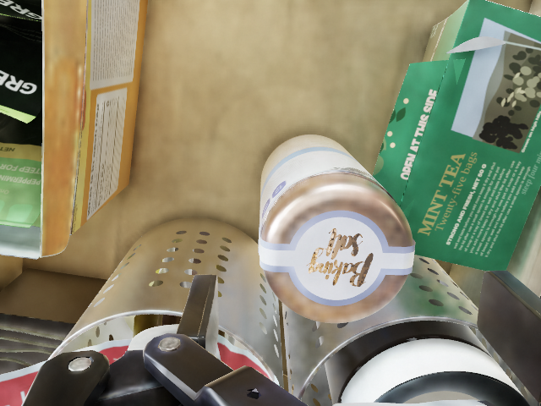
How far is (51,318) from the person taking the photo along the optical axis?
0.292 meters

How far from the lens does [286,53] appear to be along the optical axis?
12.19 inches

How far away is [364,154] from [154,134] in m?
0.143

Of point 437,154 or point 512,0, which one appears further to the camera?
point 512,0

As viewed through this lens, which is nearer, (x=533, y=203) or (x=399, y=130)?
(x=399, y=130)

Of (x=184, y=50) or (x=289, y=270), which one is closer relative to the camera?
(x=289, y=270)

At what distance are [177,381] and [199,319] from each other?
30mm

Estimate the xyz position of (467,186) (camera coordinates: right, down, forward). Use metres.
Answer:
(0.100, -0.008, 0.246)

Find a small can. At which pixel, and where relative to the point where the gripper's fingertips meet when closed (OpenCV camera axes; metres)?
[342, 259], offset (0.004, -0.004, 0.029)

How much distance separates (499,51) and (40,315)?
29.2 cm

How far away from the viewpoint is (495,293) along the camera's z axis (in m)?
0.146

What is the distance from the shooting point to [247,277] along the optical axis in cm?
27.7

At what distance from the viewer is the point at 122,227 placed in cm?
34.0

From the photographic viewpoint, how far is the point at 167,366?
0.100 meters

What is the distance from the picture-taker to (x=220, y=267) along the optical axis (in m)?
0.348

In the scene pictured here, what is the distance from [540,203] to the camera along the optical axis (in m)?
0.259

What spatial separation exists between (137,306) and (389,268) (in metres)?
0.111

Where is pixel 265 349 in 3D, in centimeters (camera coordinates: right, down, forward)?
(-0.3, 6.9, 22.6)
